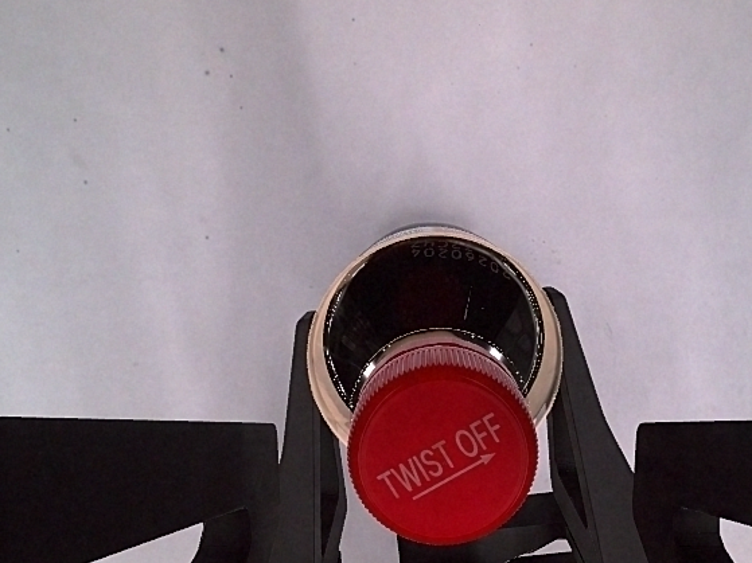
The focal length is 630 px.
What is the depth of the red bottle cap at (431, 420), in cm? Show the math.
Actual size ~ 3.0 cm
Opposite edges: (409, 352), (471, 540)
Size in pixels = sqrt((471 - 409)**2 + (540 - 352)**2) = 198 px
Distance = focal length * actual size / size in pixels = 630 * 3.0 / 198 = 9.5 cm
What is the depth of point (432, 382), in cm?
9.3
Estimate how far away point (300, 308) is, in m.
0.255
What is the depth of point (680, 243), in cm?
25.3
